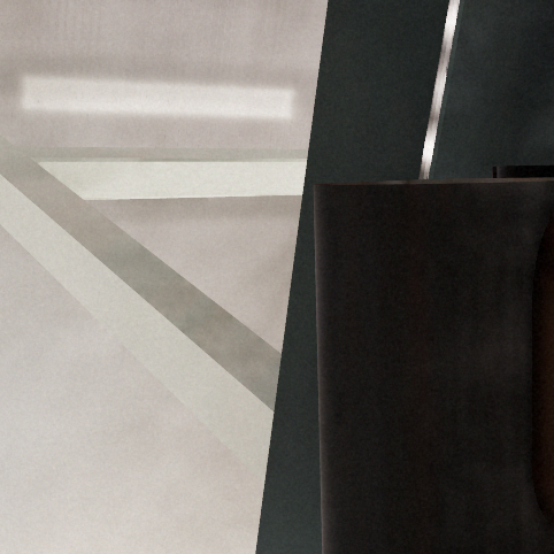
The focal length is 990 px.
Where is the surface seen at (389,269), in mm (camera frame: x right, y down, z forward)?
(5, 0, 45)

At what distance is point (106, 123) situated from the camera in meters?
0.867

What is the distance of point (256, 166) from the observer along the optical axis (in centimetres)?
73.8

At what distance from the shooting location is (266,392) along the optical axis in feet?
1.229

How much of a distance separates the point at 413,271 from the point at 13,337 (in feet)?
2.897

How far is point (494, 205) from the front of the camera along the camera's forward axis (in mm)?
44

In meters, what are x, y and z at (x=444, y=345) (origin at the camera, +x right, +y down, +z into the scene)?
(0.008, 0.003, 0.045)

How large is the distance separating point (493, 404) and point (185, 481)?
1.037 m

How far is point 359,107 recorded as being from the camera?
0.403ft

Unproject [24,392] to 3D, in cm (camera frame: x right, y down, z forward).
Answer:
(-22.6, 10.5, 91.9)

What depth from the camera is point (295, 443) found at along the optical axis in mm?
142

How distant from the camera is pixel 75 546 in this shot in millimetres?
1011

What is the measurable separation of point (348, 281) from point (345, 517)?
1.2 cm

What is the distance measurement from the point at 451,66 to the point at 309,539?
0.232 feet

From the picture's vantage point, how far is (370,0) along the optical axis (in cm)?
11.9

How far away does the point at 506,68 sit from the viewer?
113 mm

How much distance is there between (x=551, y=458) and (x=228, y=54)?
883mm

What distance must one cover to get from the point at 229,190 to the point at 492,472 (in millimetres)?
693
